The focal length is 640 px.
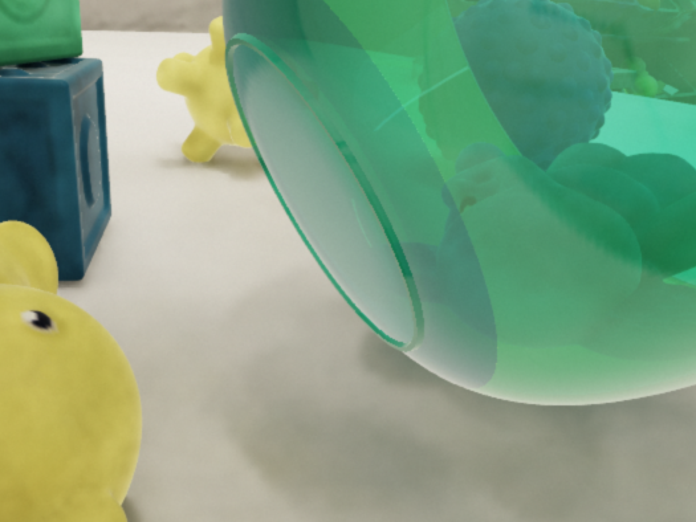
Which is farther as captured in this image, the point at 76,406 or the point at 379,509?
the point at 379,509

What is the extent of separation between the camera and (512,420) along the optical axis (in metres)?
0.133

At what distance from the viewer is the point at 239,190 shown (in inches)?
10.52

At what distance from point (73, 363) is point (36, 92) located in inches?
4.03

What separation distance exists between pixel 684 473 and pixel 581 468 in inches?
0.77

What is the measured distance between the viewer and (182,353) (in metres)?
0.149

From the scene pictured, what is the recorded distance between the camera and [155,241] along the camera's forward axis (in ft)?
0.687

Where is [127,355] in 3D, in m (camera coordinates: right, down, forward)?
(-0.049, 0.021, 0.147)

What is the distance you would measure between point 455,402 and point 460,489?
0.085ft

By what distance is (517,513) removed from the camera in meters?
0.110

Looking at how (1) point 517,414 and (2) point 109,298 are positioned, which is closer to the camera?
(1) point 517,414

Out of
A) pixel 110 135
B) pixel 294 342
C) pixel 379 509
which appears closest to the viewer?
pixel 379 509

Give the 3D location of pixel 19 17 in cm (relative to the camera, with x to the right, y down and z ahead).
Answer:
(-8.9, -6.6, 17.3)

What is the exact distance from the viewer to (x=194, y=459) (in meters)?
0.117

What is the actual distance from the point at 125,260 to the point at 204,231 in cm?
3.3

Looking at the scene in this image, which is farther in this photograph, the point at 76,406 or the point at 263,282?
the point at 263,282

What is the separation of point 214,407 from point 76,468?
0.056 metres

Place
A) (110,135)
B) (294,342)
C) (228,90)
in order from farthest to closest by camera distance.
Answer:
(110,135) → (228,90) → (294,342)

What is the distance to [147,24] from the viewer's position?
3.392 feet

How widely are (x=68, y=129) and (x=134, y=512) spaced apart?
0.325ft

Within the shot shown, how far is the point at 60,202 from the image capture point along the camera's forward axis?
0.168 metres

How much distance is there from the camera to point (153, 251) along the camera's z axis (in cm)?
20.2

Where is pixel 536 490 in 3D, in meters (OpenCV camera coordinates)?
(0.033, 0.040, 0.115)
